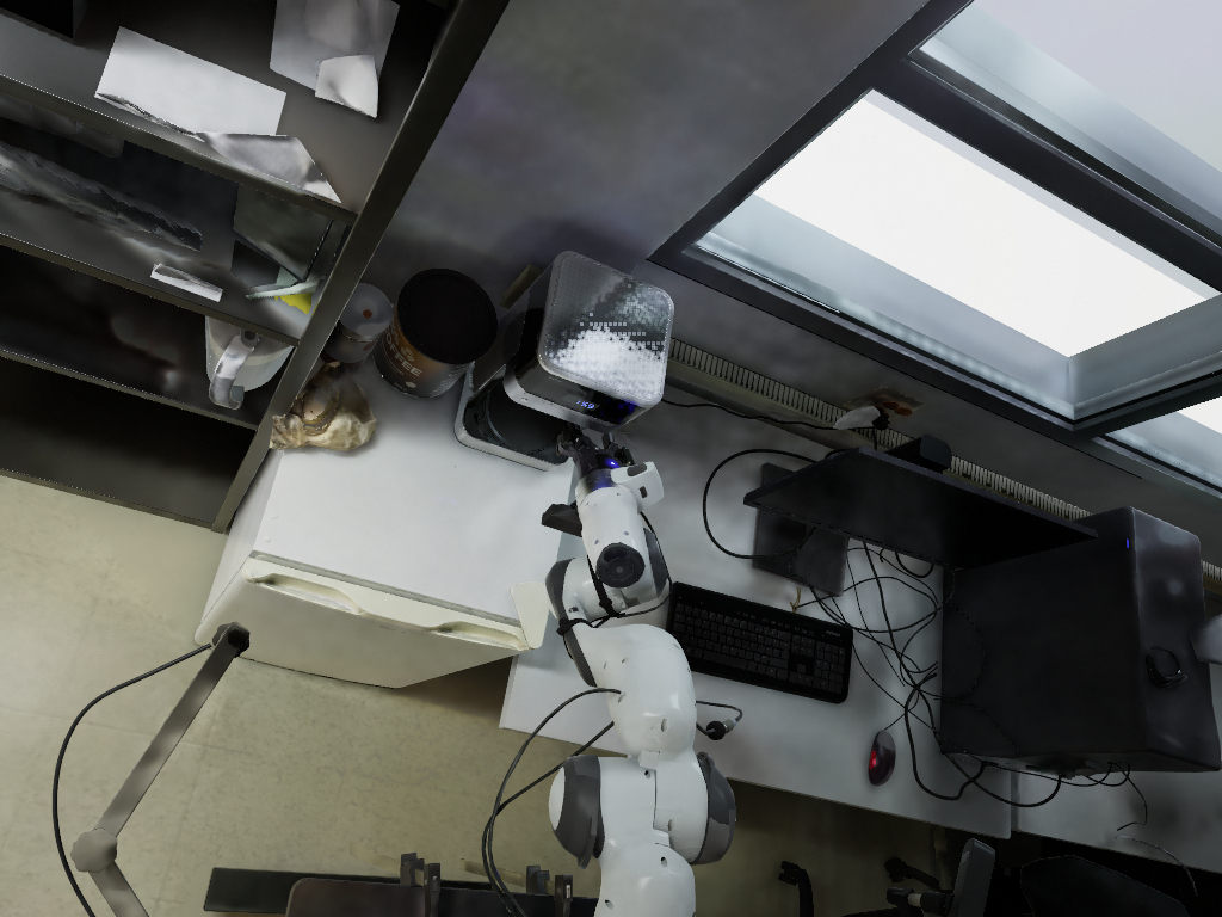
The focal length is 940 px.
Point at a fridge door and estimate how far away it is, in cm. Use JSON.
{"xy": [395, 626], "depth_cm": 149.6}
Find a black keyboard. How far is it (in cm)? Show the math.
Location: (791, 668)
Endpoints: (749, 683), (769, 605)
Apparent size = √((769 - 749)² + (683 - 605)²) = 81 px
True size ≈ 16.4 cm
Depth = focal length · true size / apparent size = 940 · 16.4 / 81 = 190.3 cm
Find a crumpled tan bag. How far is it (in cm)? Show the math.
Location: (329, 424)
Endpoints: (323, 447), (324, 362)
Apparent size = √((324 - 323)² + (447 - 362)²) = 85 px
True size ≈ 13.3 cm
Depth = focal length · true size / apparent size = 940 · 13.3 / 85 = 147.1 cm
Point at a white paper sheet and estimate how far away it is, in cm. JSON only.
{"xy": [197, 94], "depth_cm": 90.3}
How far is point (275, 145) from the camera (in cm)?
90.5
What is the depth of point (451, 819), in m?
2.232
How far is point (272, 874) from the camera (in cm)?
193.7
